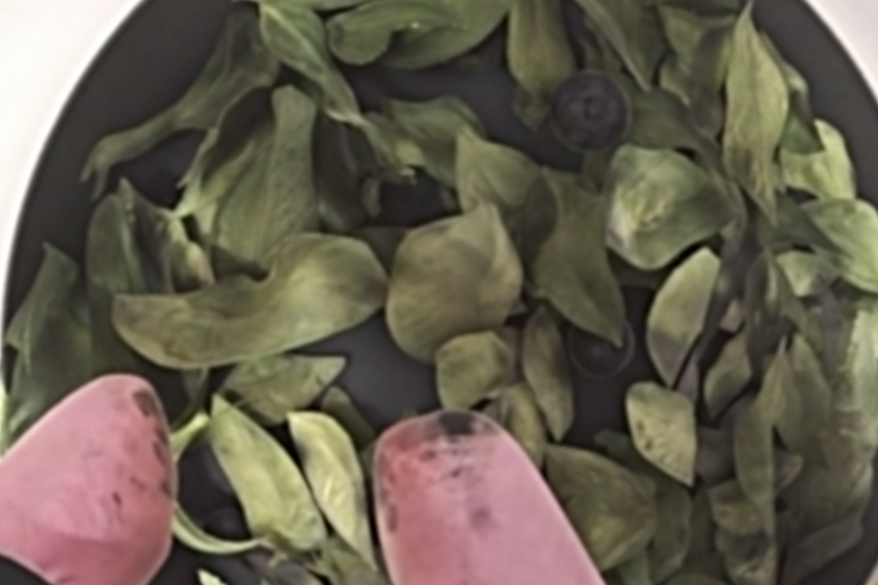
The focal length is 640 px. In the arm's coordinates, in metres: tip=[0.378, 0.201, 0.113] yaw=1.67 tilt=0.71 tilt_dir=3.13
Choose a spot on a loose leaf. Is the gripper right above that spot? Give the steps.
Loose leaf: at (241, 314)
Where the gripper would land: (283, 336)
Gap right in the image ≈ -0.009 m
Gap up in the image ≈ 0.004 m
Image right, in the arm's axes = (cos(yaw), sin(yaw)) = (cos(1.67), sin(1.67)) = (-0.099, 0.995)
Image up, in the arm's axes = (-sin(yaw), cos(yaw)) = (-0.995, -0.099)
Move = gap right × image right + gap up × image up = -0.009 × (-0.099, 0.995) + 0.004 × (-0.995, -0.099) = (-0.003, -0.009) m
Target = tip + move = (0.378, 0.201) + (-0.003, -0.009) = (0.375, 0.192) m
Distance to move = √((-0.003)² + (-0.009)²) = 0.009 m
Lined up (within 0.02 m)? 0.009 < 0.02, so yes
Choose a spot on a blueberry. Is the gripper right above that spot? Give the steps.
Blueberry: at (592, 101)
Where the gripper would land: (283, 336)
Gap right in the image ≈ 0.055 m
Gap up in the image ≈ 0.053 m
Image right, in the arm's axes = (cos(yaw), sin(yaw)) = (cos(1.67), sin(1.67)) = (-0.099, 0.995)
Image up, in the arm's axes = (-sin(yaw), cos(yaw)) = (-0.995, -0.099)
Move = gap right × image right + gap up × image up = 0.055 × (-0.099, 0.995) + 0.053 × (-0.995, -0.099) = (-0.058, 0.049) m
Target = tip + move = (0.378, 0.201) + (-0.058, 0.049) = (0.320, 0.250) m
Distance to move = √((-0.058)² + 0.049²) = 0.076 m
Lined up (within 0.02 m)? 0.076 ≥ 0.02, so no
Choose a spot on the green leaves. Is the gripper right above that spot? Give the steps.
Green leaves: at (843, 376)
Where the gripper would land: (283, 336)
Gap right in the image ≈ 0.151 m
Gap up in the image ≈ 0.003 m
Image right, in the arm's axes = (cos(yaw), sin(yaw)) = (cos(1.67), sin(1.67)) = (-0.099, 0.995)
Image up, in the arm's axes = (-sin(yaw), cos(yaw)) = (-0.995, -0.099)
Move = gap right × image right + gap up × image up = 0.151 × (-0.099, 0.995) + 0.003 × (-0.995, -0.099) = (-0.018, 0.150) m
Target = tip + move = (0.378, 0.201) + (-0.018, 0.150) = (0.360, 0.351) m
Distance to move = √((-0.018)² + 0.150²) = 0.151 m
Lined up (within 0.02 m)? 0.151 ≥ 0.02, so no
